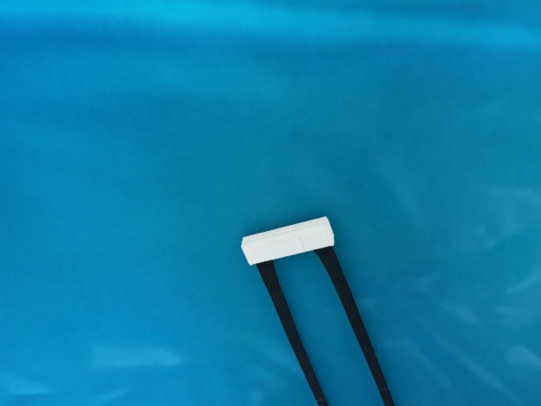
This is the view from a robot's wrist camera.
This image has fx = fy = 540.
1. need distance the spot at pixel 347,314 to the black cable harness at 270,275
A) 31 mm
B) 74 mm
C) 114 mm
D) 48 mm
A) 31 mm
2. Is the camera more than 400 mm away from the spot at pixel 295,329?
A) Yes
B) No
B) No
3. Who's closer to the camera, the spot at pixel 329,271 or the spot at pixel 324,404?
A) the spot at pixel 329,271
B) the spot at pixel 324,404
A) the spot at pixel 329,271
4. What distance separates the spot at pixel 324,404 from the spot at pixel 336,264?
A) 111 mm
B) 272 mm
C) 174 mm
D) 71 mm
D) 71 mm
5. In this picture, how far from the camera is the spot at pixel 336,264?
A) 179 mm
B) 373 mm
A) 179 mm
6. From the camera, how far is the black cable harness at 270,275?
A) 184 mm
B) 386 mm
A) 184 mm
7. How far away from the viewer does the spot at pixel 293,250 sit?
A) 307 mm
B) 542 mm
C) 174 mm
C) 174 mm
